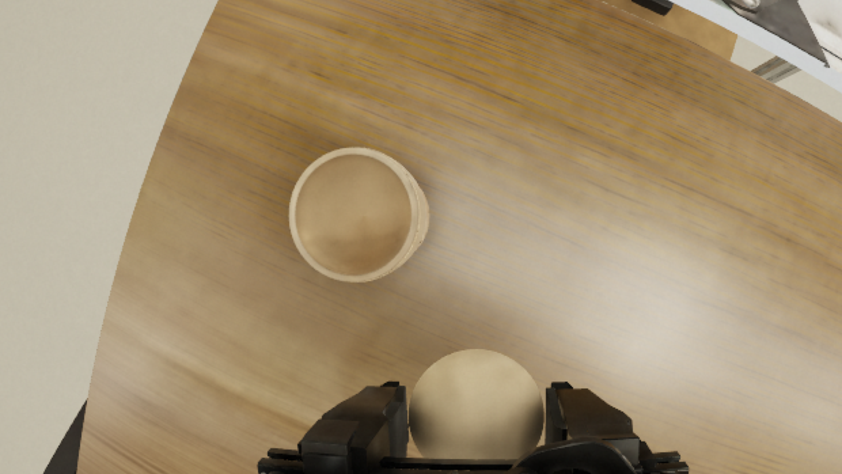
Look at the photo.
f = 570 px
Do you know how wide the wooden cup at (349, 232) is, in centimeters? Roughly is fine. approx. 5 cm
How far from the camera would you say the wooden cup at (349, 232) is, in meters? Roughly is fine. approx. 0.21 m
